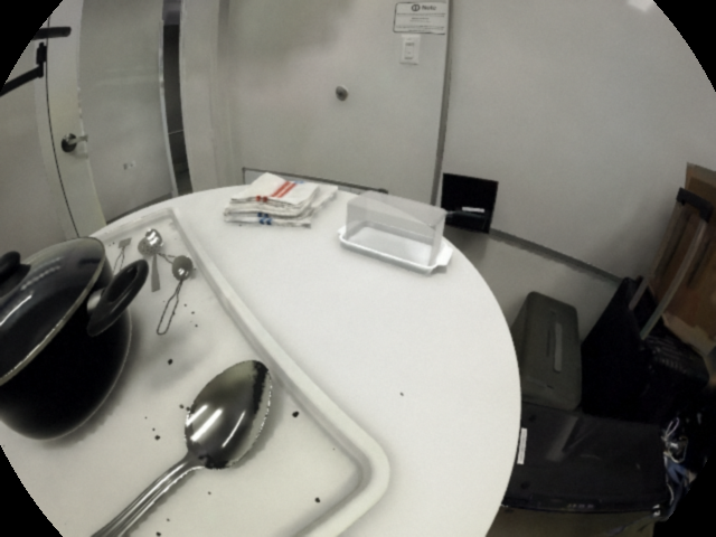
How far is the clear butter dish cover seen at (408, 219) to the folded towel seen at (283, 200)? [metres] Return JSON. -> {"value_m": 0.23}
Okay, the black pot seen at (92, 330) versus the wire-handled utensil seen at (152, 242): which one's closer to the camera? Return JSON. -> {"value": "black pot"}
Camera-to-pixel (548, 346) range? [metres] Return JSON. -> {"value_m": 0.67}
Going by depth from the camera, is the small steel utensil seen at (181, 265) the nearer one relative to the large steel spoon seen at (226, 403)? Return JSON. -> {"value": false}
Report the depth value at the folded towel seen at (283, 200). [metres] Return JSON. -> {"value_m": 0.46}
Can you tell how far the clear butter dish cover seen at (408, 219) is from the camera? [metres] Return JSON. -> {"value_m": 0.35}
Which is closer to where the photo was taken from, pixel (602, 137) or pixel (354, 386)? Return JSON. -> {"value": "pixel (354, 386)"}
